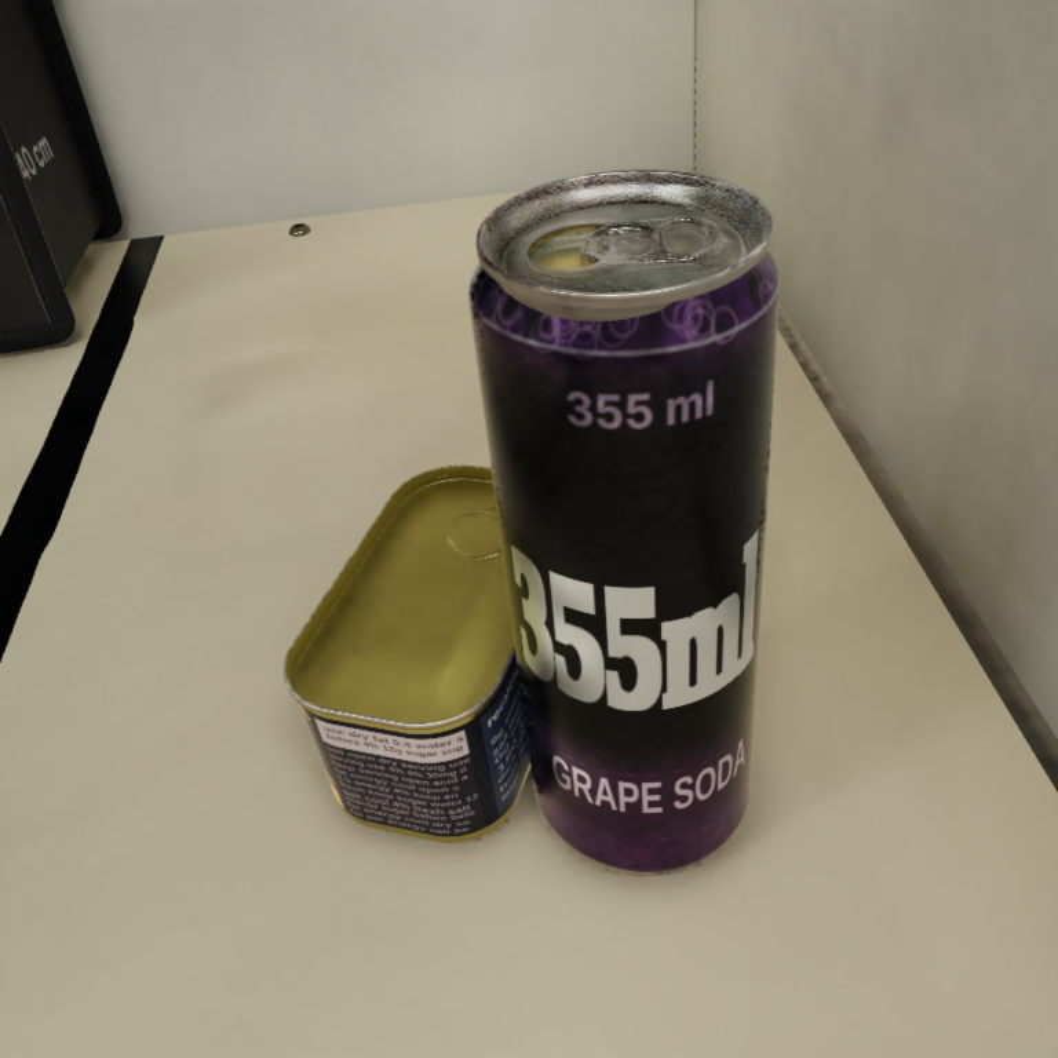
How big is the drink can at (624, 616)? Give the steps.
Actual size ≈ 15.9 cm
Edge pixels: (624, 170), (624, 872)
Size in pixels = 872 - 170 = 702 px
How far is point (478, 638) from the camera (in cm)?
27.4
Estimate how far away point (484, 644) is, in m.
0.272
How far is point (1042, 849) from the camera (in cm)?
26.7
